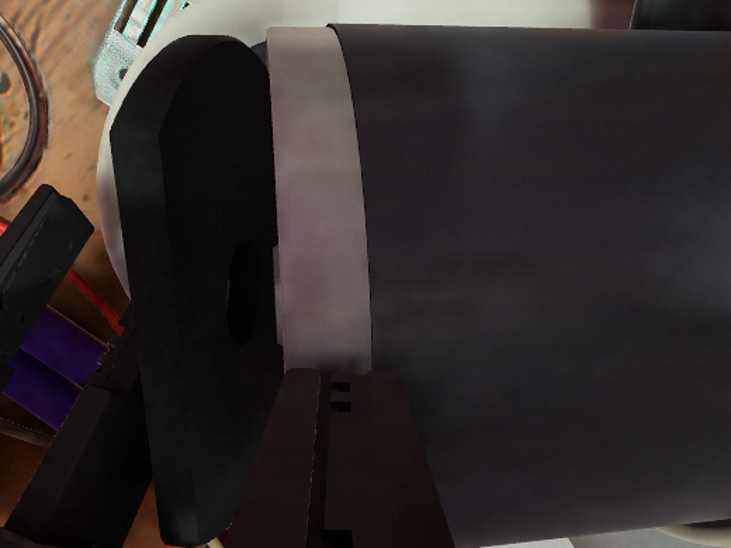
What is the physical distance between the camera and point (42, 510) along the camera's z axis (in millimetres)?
97

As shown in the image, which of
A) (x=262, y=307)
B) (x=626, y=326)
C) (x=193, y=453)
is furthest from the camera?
(x=262, y=307)

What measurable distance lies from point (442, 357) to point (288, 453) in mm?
32

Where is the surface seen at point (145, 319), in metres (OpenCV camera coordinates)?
(-0.033, 0.007, 0.093)

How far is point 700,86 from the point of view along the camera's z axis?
9.4 cm

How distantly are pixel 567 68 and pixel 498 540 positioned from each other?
0.076 m

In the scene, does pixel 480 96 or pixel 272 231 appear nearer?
pixel 480 96

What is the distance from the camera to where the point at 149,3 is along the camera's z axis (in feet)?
0.600

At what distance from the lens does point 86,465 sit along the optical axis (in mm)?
103

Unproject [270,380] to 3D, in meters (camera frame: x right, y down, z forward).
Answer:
(-0.023, 0.026, 0.150)

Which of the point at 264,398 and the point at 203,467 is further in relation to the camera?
the point at 264,398

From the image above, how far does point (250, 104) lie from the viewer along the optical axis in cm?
12.2

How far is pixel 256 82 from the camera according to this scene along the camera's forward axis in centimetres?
12.5

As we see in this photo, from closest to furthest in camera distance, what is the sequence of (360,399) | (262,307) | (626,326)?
(360,399) → (626,326) → (262,307)

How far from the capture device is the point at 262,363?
14.2 cm

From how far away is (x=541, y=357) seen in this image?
0.080 meters

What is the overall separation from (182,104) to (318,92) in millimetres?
21

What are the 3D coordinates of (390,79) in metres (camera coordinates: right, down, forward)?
(0.003, -0.028, 0.087)

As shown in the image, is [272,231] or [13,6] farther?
[13,6]

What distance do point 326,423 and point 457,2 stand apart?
0.135 m

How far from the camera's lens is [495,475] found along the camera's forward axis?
86 millimetres

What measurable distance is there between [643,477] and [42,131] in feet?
0.631

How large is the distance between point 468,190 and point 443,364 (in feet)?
0.075
